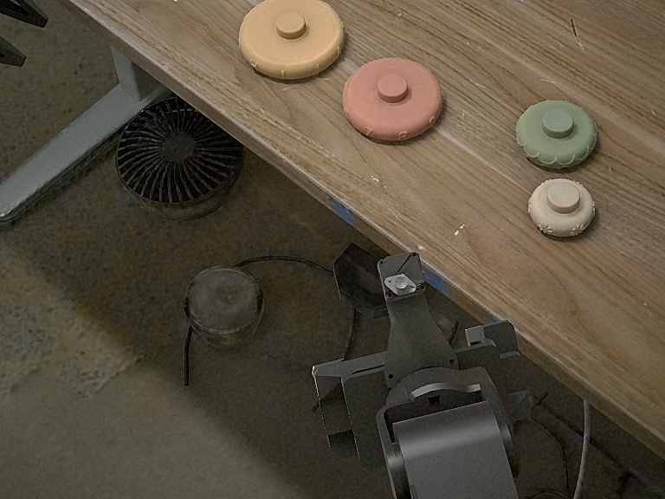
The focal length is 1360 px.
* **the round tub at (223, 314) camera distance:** 6.6 ft
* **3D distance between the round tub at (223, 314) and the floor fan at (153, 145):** 1.1 ft
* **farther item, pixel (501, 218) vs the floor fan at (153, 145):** the floor fan at (153, 145)
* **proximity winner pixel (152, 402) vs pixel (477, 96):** pixel (477, 96)
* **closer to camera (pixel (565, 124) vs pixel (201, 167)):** pixel (565, 124)
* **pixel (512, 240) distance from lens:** 3.6 ft
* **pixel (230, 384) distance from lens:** 6.6 ft
